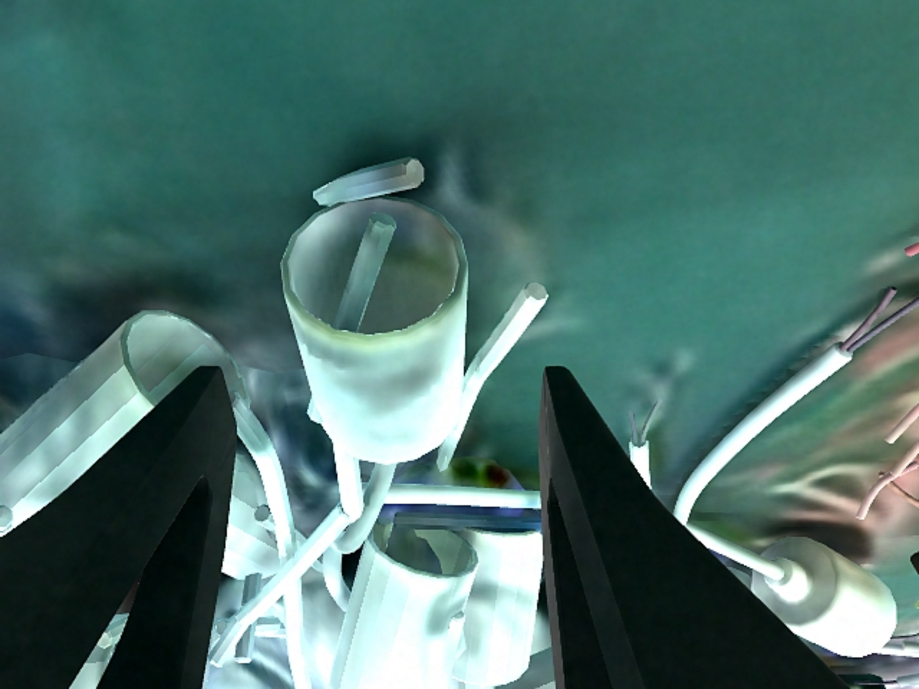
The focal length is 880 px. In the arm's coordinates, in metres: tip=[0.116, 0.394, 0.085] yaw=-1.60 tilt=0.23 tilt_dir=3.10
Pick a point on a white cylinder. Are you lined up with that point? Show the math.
White cylinder: at (853, 603)
Where the gripper would land: (387, 368)
Gap right in the picture ≈ 0.120 m
Gap up in the picture ≈ -0.135 m
Picture right, in the arm's axes = (cos(yaw), sin(yaw)) = (cos(-1.60), sin(-1.60)) = (-0.029, -1.000)
Picture up, in the arm's axes = (-sin(yaw), cos(yaw)) = (1.000, -0.029)
Move = gap right · picture right + gap up · picture up = 0.120 · (-0.029, -1.000) + (-0.135) · (1.000, -0.029) = (-0.138, -0.116) m
New position = tip + move = (0.116, 0.394) + (-0.138, -0.116) = (-0.022, 0.278) m
Distance to move = √((-0.138)² + (-0.116)²) = 0.180 m
Lined up (within 0.02 m)? 0.180 ≥ 0.02, so no
